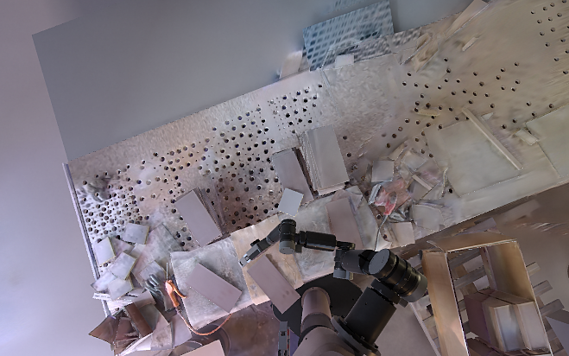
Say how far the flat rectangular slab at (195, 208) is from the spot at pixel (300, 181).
Approx. 0.55 m.
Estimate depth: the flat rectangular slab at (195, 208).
Approx. 1.54 m.
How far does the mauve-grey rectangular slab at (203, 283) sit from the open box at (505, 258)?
Approx. 1.79 m.
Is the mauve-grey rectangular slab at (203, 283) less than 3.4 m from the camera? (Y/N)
Y.
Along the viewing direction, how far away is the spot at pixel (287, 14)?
Approx. 1.83 m.
